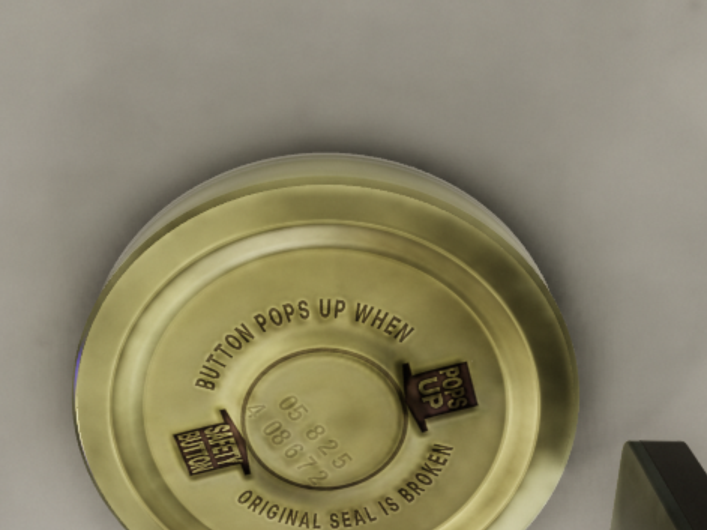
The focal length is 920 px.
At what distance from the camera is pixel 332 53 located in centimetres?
11.1

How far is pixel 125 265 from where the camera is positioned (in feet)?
0.356

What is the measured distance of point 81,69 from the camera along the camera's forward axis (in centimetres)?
11.0

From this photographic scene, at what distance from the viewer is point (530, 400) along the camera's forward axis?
0.117 meters

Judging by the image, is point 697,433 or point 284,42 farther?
point 697,433

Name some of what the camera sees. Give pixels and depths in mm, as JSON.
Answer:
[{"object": "gold lid", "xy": [300, 437], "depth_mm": 119}]

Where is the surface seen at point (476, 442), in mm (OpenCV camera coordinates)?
(16, 23, 120)

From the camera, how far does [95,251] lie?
119mm

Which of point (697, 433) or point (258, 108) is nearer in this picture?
point (258, 108)

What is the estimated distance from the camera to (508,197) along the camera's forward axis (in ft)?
0.388

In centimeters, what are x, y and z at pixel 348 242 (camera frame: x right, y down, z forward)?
(-0.1, -0.3, 10.9)

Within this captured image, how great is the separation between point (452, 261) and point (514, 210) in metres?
0.015

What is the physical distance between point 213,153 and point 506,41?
0.038 metres

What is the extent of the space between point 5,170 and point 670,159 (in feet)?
0.275

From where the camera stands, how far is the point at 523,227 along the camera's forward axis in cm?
12.0

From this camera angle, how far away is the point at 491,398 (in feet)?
0.387

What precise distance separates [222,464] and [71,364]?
0.026 metres
